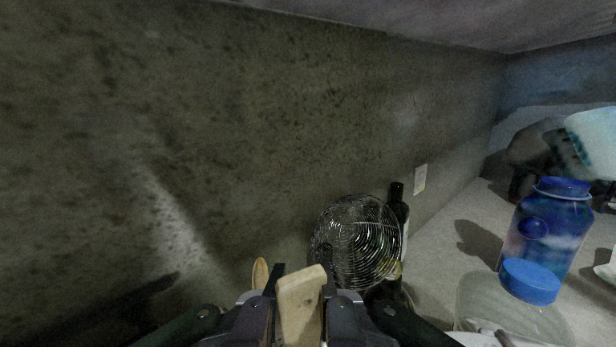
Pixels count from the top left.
**Question:** Advance the TCP 8.7 cm along its approach direction: would it remain short of the round wire mesh utensil at (316, 236)?
**Answer:** yes

**Question:** Where is the round wire mesh utensil at (316, 236) left-right relative to the gripper fingers, and how far (centimeters)? Answer in a sentence.
**Answer:** The left/right gap between the gripper fingers and the round wire mesh utensil at (316, 236) measures 1.7 cm to the right.

